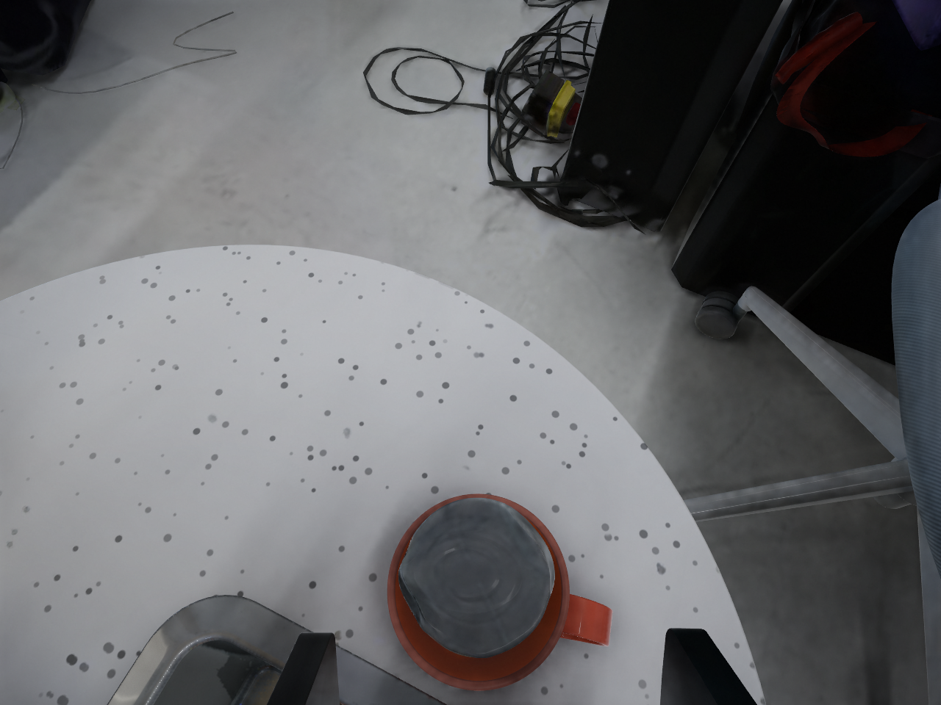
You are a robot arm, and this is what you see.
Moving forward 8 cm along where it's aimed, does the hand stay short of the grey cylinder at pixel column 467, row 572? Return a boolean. false
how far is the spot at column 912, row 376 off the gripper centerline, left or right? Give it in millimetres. 304 mm to the right
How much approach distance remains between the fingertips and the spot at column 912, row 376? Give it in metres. 0.275 m
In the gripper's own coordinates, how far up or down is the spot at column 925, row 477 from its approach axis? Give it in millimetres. 58 mm down
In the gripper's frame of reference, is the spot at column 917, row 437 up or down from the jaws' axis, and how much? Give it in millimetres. 35 mm down
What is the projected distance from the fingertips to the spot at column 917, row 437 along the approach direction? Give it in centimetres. 25.1 cm
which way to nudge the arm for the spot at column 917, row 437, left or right right
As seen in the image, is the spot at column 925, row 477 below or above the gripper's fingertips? above
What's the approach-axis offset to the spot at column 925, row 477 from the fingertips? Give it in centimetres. 23.6 cm
